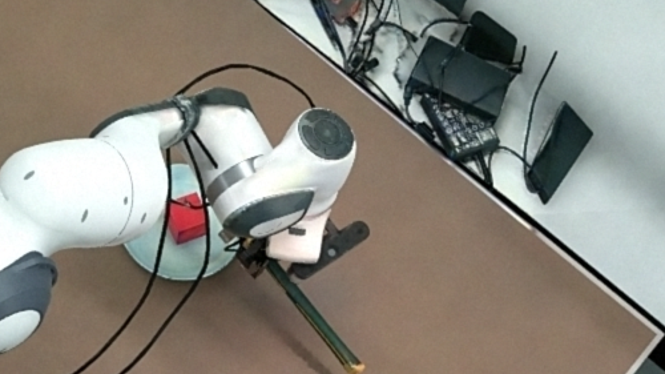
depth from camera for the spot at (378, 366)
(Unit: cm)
Roughly 201 cm
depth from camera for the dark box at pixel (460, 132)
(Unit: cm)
Roughly 218 cm
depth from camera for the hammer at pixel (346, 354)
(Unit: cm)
Roughly 190 cm
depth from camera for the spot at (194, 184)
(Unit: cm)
Roughly 208 cm
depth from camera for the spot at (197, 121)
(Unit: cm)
Roughly 160 cm
